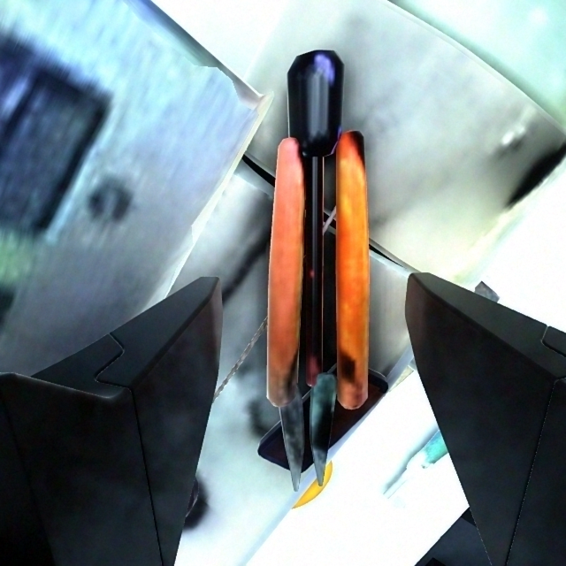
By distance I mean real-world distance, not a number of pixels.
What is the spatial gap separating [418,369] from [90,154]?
0.240 feet

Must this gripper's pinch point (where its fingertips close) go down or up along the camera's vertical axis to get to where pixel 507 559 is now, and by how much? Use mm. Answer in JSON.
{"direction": "down", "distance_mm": 36}

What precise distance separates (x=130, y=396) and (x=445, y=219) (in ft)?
0.301

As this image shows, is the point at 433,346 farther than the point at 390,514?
No

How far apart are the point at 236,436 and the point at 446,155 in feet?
0.312

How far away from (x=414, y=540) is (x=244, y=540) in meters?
0.275

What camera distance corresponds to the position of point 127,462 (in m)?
0.061

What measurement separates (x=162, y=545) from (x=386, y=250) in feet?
0.274

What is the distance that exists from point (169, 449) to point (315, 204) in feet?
0.215

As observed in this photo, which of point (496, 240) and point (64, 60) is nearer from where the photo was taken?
point (64, 60)

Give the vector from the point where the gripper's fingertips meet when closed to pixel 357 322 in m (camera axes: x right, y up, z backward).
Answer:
(0.011, -0.006, -0.012)

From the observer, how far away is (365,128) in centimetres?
12.0

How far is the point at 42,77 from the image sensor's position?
0.081m

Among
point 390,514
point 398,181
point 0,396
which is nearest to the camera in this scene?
point 0,396

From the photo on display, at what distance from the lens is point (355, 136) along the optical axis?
0.380 ft

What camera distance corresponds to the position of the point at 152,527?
0.229 ft

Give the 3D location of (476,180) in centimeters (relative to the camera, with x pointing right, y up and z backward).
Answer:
(4.5, 2.4, -12.3)

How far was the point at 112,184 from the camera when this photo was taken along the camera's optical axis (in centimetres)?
10.0

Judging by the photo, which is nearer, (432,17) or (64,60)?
(64,60)

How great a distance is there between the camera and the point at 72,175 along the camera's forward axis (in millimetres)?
94

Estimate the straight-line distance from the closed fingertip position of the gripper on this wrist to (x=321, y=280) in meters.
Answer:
0.014

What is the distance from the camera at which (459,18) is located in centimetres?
12.7

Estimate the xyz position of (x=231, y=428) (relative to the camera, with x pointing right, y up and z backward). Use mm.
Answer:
(-15, -42, -153)

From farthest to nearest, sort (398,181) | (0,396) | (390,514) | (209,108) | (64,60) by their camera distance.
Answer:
(390,514)
(398,181)
(209,108)
(64,60)
(0,396)

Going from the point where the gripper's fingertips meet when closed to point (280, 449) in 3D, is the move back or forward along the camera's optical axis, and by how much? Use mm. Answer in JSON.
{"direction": "forward", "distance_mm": 30}

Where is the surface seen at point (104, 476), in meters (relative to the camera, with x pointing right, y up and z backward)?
(-0.019, -0.020, -0.055)

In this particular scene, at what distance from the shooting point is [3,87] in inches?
3.09
